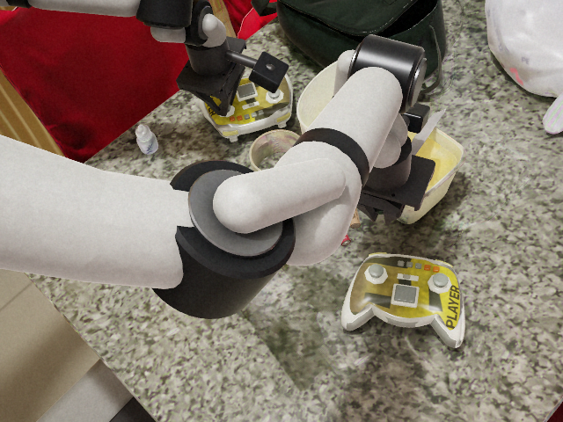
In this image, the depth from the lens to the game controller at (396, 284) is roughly 82.1 centimeters.
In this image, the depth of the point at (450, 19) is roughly 113.1 centimeters.
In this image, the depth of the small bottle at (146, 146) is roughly 102.3 centimeters.
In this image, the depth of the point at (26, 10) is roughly 96.5 centimeters.
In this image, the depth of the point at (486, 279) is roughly 86.1 centimeters.
